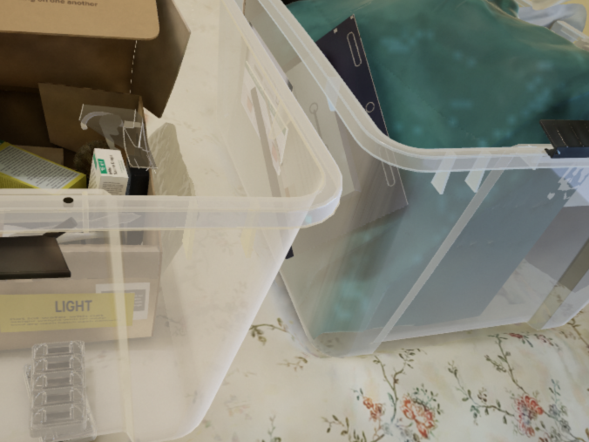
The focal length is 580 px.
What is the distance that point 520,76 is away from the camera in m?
0.458

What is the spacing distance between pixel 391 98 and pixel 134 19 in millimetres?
239

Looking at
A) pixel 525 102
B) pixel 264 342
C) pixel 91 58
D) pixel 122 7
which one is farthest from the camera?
pixel 91 58

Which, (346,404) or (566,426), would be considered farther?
(566,426)

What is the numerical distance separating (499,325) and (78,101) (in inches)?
20.86

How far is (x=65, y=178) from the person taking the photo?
1.842ft

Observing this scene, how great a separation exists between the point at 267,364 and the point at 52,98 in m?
0.368

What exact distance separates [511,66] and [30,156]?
0.452 meters

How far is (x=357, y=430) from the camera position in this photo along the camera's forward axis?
494 millimetres

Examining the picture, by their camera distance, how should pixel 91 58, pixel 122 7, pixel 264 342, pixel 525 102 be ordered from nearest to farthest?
pixel 525 102 < pixel 122 7 < pixel 264 342 < pixel 91 58

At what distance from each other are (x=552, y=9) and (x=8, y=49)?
2.033 feet

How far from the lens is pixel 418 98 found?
515 millimetres

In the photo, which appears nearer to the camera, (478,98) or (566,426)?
(478,98)

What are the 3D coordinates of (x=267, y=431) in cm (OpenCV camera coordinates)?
(-2.2, 16.7, 46.2)

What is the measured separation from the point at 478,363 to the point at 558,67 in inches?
11.53

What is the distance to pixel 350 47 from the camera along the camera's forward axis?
56.3cm

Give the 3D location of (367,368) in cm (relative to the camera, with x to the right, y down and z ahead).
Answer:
(6.8, 13.7, 54.1)

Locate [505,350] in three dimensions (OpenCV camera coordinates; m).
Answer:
(0.220, 0.135, 0.605)

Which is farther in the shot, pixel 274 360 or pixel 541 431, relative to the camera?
pixel 541 431

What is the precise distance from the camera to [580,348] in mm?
654

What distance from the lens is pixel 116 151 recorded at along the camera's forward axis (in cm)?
54.6

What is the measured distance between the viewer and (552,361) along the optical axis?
2.021 ft

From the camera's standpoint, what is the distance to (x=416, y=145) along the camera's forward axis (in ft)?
1.682
